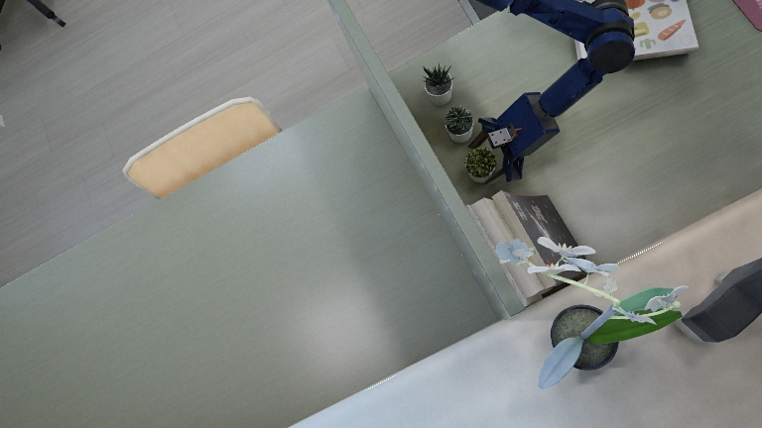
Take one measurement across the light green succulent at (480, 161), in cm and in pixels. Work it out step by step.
Actual span ≈ 6.9 cm
Edges: (473, 179), (486, 148)
Span in the image = √((486 - 473)² + (179 - 148)²) = 34 px
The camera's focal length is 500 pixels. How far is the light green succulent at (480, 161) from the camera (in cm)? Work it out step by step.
Depth = focal length × actual span / span in the image = 500 × 6.9 / 34 = 101.5 cm
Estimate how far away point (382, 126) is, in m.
1.097
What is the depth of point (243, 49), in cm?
211.1
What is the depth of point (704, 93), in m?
0.971
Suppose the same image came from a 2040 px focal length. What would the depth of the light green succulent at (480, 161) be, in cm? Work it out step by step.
Depth = focal length × actual span / span in the image = 2040 × 6.9 / 34 = 414.0 cm
